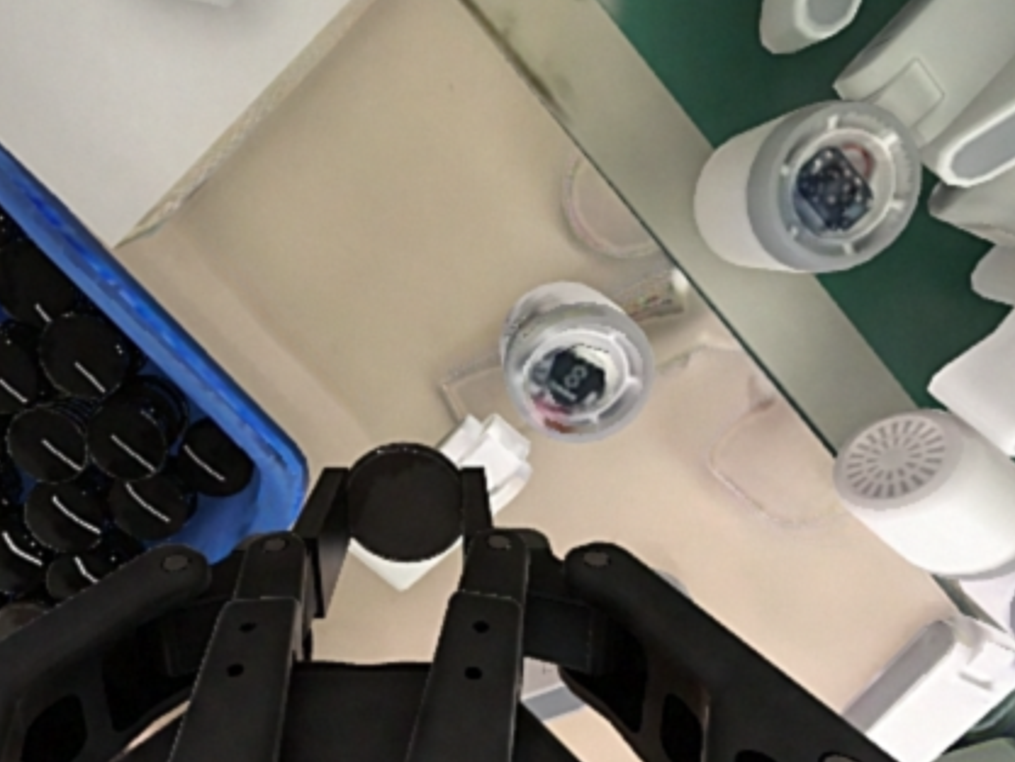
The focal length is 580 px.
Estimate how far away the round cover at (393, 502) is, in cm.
16.2
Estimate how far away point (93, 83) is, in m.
0.21
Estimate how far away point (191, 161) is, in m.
0.22
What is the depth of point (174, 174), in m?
0.22
